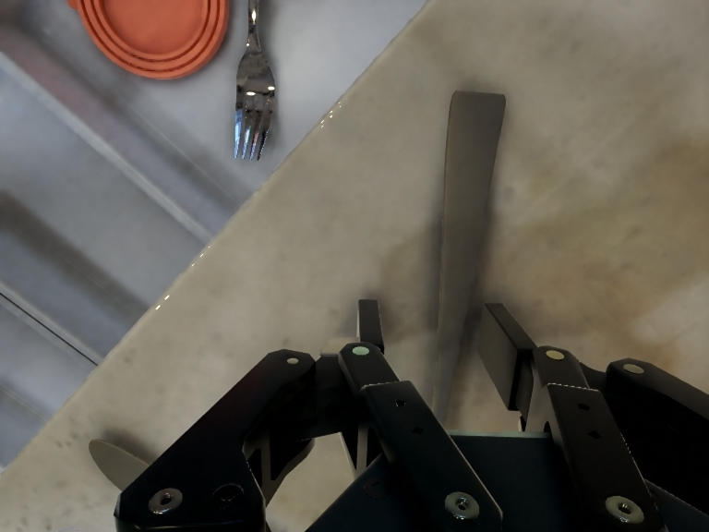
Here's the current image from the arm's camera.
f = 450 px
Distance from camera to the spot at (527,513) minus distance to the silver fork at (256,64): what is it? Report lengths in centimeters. -20.7cm
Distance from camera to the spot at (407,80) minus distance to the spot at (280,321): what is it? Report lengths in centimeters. -2.5cm
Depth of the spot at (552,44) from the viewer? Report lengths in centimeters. 14.2cm
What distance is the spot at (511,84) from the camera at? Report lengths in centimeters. 14.5cm
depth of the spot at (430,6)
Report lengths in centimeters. 13.9cm
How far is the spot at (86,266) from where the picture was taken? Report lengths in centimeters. 33.3cm
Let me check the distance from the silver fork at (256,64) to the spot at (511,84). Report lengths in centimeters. 19.2cm
